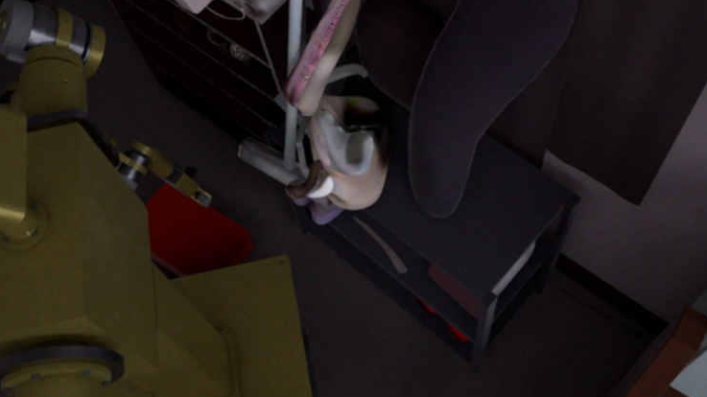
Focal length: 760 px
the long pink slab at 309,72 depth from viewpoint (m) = 1.41
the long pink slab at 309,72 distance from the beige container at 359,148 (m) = 0.17
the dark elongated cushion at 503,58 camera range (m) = 1.26
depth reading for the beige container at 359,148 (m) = 1.46
